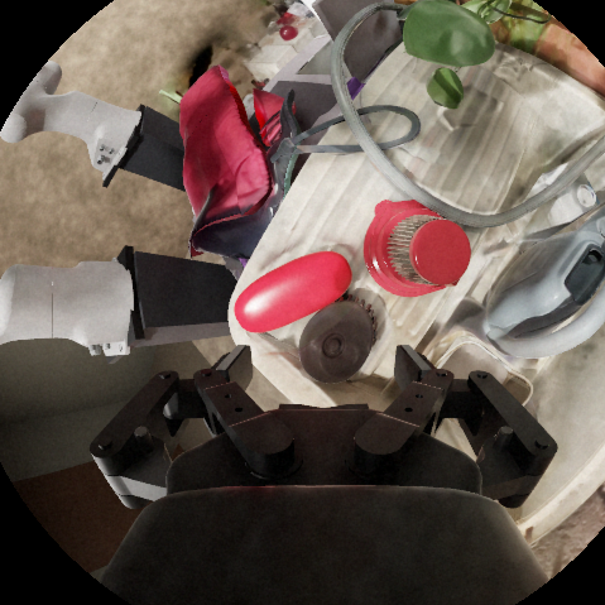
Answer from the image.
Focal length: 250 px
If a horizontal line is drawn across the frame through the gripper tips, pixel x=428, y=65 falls above it.
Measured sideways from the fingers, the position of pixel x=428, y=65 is 0.137 m right.
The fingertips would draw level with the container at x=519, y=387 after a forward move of 0.136 m.
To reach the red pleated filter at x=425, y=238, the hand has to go right.
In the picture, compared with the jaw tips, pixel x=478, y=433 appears lower.
